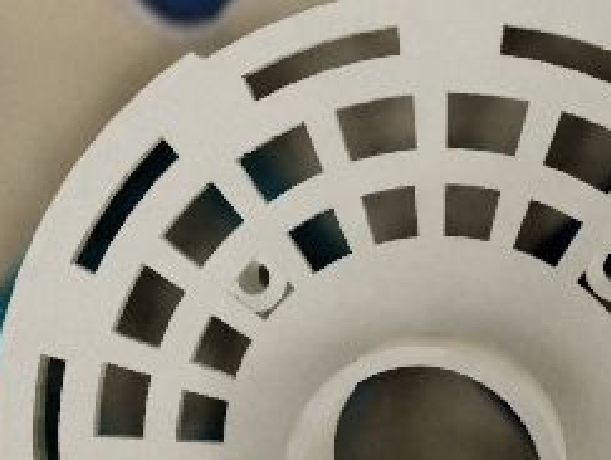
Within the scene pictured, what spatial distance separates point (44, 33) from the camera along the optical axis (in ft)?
0.604

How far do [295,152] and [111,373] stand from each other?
1.51 inches

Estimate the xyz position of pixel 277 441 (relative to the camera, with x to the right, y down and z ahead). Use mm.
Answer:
(-3, 25, 163)

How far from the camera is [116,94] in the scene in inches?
7.17

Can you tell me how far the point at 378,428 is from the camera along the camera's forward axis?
176mm

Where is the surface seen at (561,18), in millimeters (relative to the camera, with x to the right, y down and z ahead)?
(29, -23, 156)

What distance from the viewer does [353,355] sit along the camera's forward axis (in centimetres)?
16.1

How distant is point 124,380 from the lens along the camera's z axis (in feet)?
0.598

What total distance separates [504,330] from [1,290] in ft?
0.228

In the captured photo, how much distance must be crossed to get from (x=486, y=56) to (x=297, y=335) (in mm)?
39

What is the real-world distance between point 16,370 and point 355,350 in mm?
43

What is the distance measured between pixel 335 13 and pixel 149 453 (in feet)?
0.187

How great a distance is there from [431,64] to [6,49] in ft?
0.199

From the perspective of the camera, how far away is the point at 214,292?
0.539 ft

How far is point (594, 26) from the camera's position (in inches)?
6.12

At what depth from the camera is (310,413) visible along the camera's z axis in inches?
5.71

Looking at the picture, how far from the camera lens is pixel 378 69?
16.0 cm

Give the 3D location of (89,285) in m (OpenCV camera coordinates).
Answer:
(-0.026, 0.007, 0.167)
